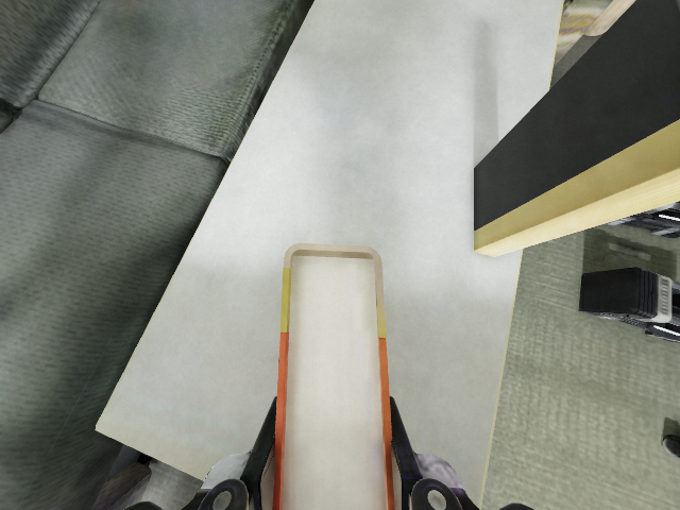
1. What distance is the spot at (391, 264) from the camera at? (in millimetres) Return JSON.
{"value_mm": 358}
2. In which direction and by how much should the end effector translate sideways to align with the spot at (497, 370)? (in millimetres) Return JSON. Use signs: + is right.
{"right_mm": 240}
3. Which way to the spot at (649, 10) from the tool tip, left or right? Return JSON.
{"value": "right"}
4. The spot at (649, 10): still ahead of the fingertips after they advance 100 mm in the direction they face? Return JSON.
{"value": false}
